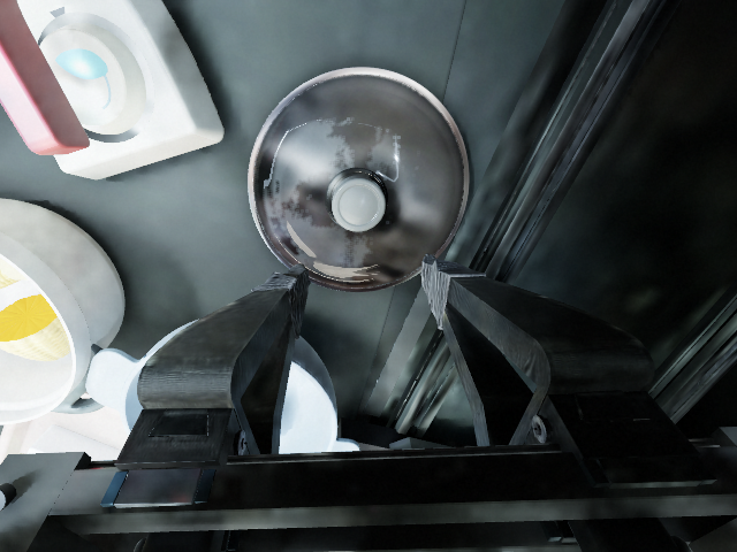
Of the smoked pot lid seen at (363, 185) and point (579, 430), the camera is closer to point (579, 430).
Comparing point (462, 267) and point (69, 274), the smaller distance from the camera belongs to point (462, 267).
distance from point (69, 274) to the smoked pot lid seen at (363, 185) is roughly 15.0 centimetres
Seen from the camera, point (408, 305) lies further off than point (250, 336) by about 14.8 centimetres.
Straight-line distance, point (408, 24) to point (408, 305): 15.2 centimetres.
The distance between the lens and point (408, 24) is 16.1 centimetres.
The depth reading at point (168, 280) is 20.3 centimetres.
